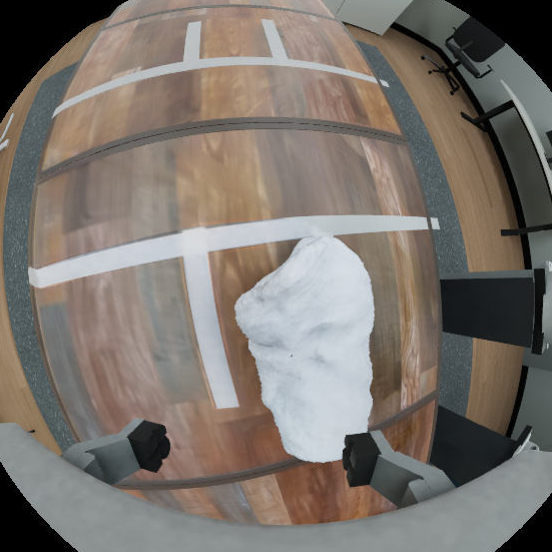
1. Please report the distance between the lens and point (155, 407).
0.210 m.
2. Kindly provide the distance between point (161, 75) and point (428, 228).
0.483 m.
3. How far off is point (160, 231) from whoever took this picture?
0.224 m.
